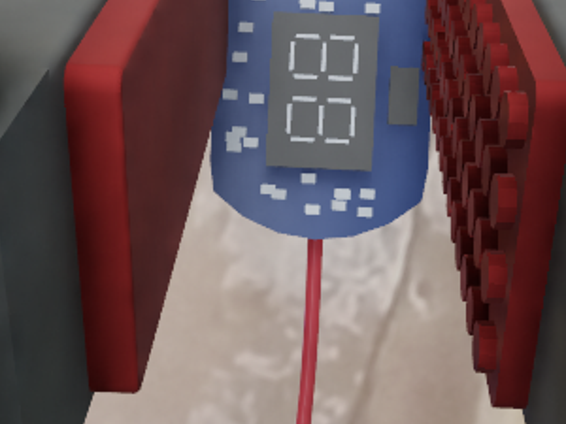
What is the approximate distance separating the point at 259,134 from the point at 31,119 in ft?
0.206

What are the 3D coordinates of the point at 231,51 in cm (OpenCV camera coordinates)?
(-0.5, -1.7, 11.1)

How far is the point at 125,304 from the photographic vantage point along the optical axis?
2.41 inches

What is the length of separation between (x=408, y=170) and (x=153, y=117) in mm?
50

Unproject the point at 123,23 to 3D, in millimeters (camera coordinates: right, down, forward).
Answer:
(-9, -11, 61)

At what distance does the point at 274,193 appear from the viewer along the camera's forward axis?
0.111 metres

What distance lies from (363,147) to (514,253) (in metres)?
0.051

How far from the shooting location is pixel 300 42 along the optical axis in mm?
109

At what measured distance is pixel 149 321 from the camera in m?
0.068

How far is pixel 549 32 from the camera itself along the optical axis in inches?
2.38

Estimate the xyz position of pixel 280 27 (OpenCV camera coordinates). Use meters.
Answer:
(0.000, -0.019, 0.109)

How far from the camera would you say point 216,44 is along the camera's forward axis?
100 millimetres

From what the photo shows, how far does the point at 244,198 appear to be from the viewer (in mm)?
111

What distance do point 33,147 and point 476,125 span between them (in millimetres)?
31

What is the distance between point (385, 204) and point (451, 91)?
0.091 ft

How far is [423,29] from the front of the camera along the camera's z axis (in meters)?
0.110

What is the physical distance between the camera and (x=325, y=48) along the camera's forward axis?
108mm
